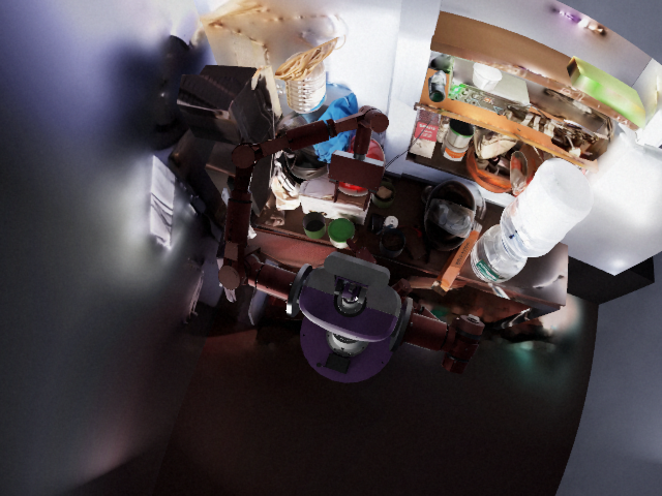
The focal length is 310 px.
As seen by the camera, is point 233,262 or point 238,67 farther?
point 238,67

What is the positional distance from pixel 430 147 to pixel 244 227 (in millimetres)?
872

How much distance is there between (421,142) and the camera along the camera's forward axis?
4.087 feet

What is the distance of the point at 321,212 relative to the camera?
144.3 cm

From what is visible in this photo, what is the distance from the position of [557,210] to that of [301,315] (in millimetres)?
1675

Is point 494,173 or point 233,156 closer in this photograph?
point 233,156

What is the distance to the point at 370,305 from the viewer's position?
833 millimetres

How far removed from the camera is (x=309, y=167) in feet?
4.252

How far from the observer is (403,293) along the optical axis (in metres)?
1.204

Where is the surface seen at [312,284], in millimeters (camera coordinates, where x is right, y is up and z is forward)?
(-51, -103, 863)

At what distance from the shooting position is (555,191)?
0.752 meters

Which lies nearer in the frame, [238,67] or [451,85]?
[451,85]

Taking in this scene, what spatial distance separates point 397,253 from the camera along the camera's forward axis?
4.436 feet

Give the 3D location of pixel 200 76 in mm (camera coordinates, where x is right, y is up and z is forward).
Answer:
(-480, 628, 947)

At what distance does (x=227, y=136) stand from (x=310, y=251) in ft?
2.486

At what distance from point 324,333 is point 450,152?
1.183 metres

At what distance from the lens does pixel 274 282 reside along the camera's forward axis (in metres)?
0.934
